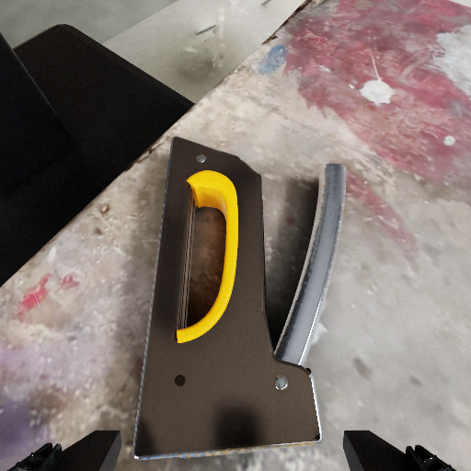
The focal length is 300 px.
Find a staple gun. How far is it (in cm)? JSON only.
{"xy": [203, 379], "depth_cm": 13.3}
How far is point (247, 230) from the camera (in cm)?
16.4
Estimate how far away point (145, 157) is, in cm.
21.4
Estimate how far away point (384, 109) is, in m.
0.233
